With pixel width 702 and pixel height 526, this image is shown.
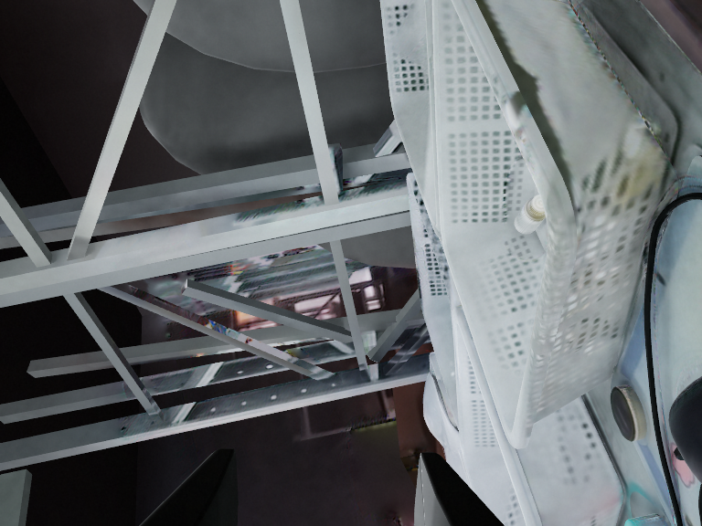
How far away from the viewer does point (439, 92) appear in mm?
720

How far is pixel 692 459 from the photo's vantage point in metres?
0.480

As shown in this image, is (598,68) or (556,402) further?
(556,402)

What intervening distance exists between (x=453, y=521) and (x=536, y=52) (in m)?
0.520

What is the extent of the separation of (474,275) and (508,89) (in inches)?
15.02

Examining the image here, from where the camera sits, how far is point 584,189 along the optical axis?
18.02 inches

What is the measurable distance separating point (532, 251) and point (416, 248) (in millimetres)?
422

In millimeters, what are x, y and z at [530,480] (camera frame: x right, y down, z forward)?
(184, 223, 725)

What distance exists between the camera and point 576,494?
0.719 meters

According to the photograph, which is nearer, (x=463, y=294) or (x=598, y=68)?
(x=598, y=68)

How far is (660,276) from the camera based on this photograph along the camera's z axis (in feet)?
1.777

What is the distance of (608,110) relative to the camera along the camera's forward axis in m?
0.520

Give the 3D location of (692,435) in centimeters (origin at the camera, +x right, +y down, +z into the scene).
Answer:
(22.6, 11.4, 46.9)

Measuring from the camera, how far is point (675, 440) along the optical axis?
1.627 ft

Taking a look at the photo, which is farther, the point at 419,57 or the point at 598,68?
the point at 419,57

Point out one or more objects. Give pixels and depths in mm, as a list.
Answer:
- black cable [649, 363]: 556 mm

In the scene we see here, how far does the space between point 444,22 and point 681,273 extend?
0.312 metres

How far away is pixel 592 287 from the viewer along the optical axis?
0.532 metres
